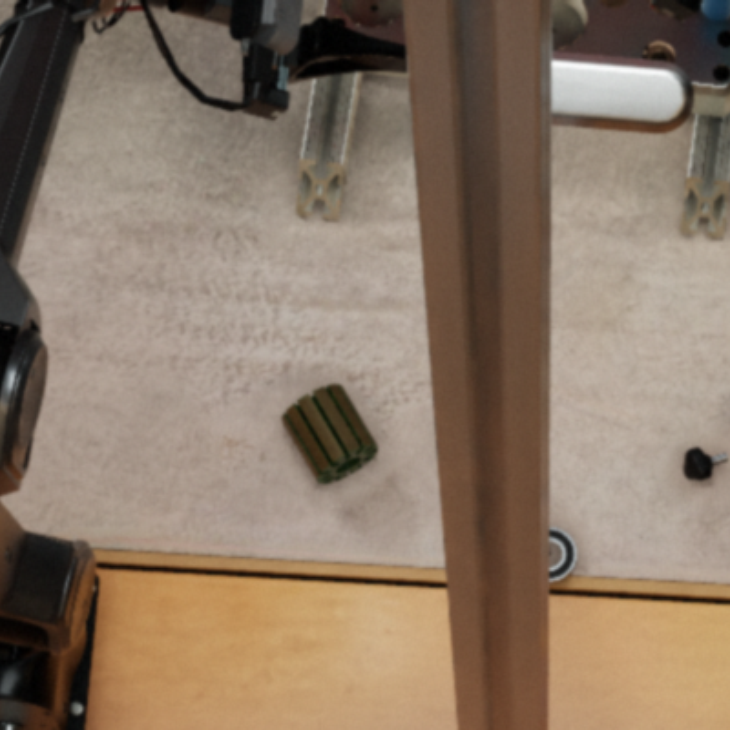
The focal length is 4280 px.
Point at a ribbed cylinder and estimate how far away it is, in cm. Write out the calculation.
Position in the image: (333, 442)
Edge pixels: (299, 452), (359, 416)
Apparent size = √((359 - 299)² + (452 - 416)²) = 70 px
Physical size ≈ 3.9 cm
Distance from the camera = focal length × physical size / apparent size = 4280 × 3.9 / 70 = 238.5 cm
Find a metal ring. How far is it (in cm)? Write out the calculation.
Position in the image: (568, 559)
Edge pixels: (563, 531), (563, 582)
Apparent size = 582 - 531 = 51 px
Physical size ≈ 2.9 cm
Distance from the camera = focal length × physical size / apparent size = 4280 × 2.9 / 51 = 243.4 cm
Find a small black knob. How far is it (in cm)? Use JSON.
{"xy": [694, 468], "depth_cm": 242.3}
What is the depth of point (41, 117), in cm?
207.1
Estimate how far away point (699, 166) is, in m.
2.472
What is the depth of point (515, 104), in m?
1.272
